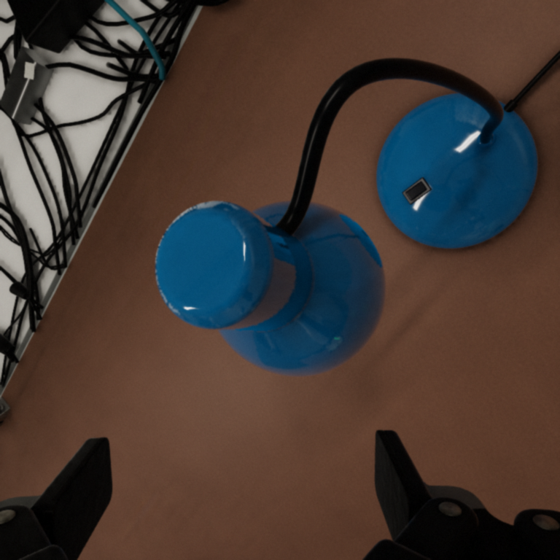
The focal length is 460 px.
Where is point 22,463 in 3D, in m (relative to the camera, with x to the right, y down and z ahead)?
(-0.484, 0.345, 0.867)

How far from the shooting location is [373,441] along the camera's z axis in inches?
21.32

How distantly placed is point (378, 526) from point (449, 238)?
35.5 centimetres

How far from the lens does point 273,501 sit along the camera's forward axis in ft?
2.03

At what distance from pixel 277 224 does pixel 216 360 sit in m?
0.43

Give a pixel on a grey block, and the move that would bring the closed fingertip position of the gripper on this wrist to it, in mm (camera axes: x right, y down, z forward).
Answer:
(28, 68), offset (-358, -369, 518)

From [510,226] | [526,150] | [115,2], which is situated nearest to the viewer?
[526,150]

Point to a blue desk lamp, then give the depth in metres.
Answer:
(306, 259), 0.225 metres

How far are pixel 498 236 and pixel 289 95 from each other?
27.3 centimetres

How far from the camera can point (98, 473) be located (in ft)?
0.46

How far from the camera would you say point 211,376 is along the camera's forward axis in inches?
25.01

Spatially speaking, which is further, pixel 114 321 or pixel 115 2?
pixel 114 321

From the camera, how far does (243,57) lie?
54.3 cm

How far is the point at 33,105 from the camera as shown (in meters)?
0.71

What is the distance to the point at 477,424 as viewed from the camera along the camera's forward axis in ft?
1.59

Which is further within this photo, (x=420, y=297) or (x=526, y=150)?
(x=420, y=297)

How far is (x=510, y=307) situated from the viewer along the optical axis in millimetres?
455

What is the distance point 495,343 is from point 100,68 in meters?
0.63

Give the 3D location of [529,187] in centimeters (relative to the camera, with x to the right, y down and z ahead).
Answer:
(22.7, -8.5, 42.1)

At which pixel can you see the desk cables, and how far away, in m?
(149, 52), 0.596 m
